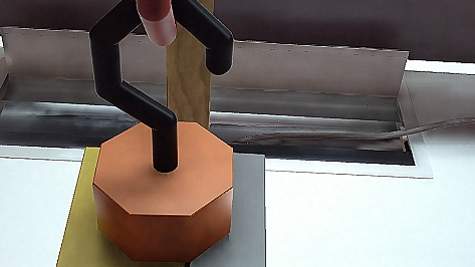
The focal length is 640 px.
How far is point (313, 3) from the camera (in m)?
0.599
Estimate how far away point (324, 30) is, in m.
0.619
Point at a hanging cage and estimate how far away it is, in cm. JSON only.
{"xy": [133, 221], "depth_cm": 11.0}
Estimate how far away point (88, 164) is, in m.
0.136
